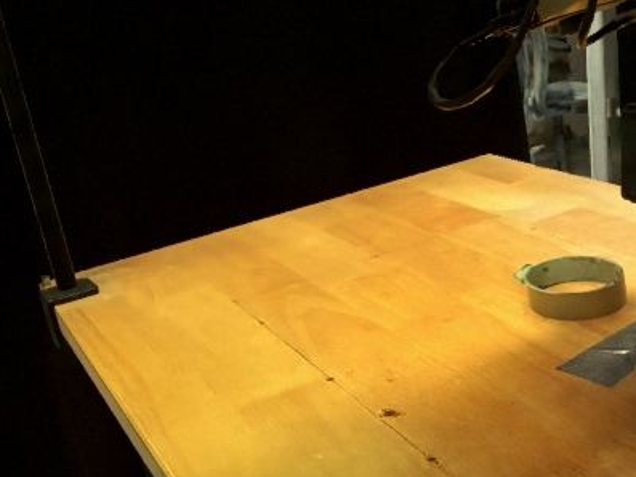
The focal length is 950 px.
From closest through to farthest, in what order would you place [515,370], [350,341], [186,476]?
[186,476] < [515,370] < [350,341]

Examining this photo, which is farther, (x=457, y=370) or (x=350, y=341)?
(x=350, y=341)

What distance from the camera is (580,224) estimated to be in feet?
3.10

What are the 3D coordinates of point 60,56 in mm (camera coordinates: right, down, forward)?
(-279, -197, 1063)

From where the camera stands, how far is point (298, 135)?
1203 millimetres

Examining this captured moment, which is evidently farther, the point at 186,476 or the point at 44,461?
the point at 44,461

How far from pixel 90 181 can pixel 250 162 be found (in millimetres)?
193

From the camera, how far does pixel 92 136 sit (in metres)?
1.10

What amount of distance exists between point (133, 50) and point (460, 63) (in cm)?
45.8

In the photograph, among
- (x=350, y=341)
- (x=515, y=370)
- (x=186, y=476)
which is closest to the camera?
(x=186, y=476)

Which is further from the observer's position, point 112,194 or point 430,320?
point 112,194

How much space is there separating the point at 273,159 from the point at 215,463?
613 millimetres

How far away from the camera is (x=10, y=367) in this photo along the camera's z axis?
1.11 metres

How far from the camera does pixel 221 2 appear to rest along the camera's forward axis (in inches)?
44.16

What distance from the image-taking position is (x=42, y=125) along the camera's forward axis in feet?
3.50

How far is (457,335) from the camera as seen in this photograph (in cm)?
75.2

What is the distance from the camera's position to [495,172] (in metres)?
1.18

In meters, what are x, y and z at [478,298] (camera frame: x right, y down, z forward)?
(0.138, 0.052, 0.814)

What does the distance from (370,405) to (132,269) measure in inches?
18.07

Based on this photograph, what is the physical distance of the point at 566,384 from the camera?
0.65 metres

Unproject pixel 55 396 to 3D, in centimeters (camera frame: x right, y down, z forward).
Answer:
(-30.7, 18.6, 113.7)

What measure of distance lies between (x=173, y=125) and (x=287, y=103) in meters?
0.15

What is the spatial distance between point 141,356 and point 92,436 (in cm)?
39.1
